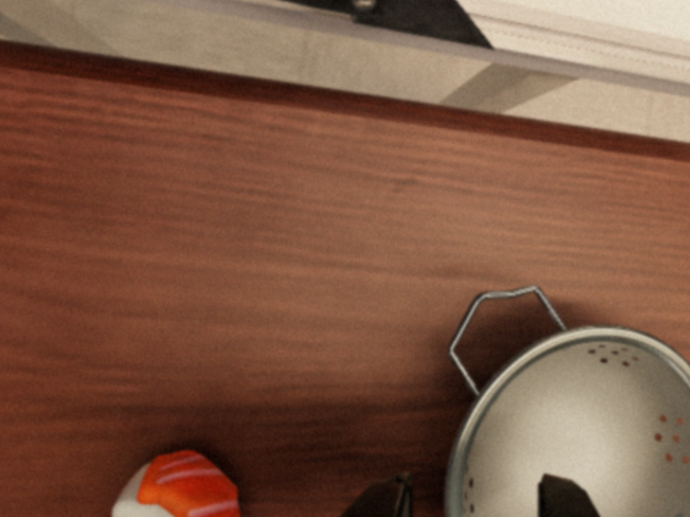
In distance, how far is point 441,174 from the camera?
20.9 centimetres

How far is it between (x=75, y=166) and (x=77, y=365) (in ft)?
0.20

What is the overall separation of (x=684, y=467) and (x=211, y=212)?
0.599ft

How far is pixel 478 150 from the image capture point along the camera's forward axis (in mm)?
208

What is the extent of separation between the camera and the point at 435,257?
211 millimetres

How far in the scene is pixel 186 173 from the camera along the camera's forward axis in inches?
8.05

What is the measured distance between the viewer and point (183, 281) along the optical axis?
20.8 cm

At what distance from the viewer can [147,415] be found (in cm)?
21.1

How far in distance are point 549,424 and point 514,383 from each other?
26 mm

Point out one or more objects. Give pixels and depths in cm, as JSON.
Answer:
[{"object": "silver colander", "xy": [582, 432], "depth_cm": 21.0}]

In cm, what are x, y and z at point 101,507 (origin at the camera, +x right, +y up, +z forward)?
(-7.0, -7.5, 21.3)

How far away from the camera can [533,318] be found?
216mm

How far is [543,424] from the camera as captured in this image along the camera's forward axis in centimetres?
20.9

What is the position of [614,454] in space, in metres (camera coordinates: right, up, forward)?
(0.099, -0.073, 0.209)

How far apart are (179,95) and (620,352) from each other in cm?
16.7

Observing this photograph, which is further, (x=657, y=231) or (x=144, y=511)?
(x=657, y=231)

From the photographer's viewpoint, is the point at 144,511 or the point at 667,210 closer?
the point at 144,511

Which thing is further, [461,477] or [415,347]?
[415,347]
